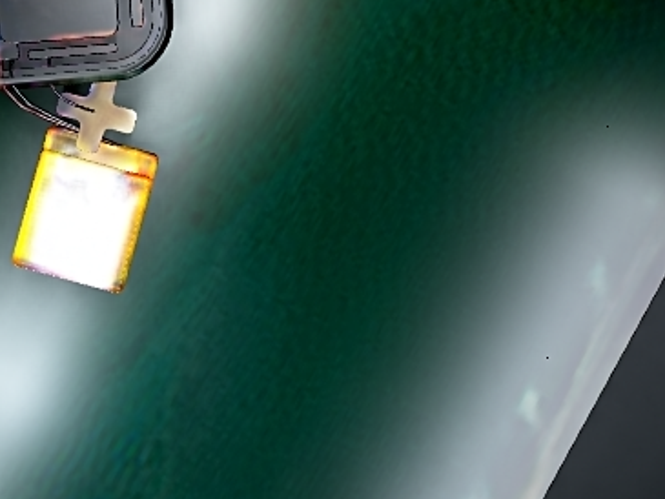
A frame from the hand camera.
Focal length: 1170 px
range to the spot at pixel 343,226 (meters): 0.250
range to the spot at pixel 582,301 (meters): 0.262
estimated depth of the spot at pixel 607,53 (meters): 0.255
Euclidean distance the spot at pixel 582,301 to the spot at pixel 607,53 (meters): 0.052
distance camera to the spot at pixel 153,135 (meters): 0.240
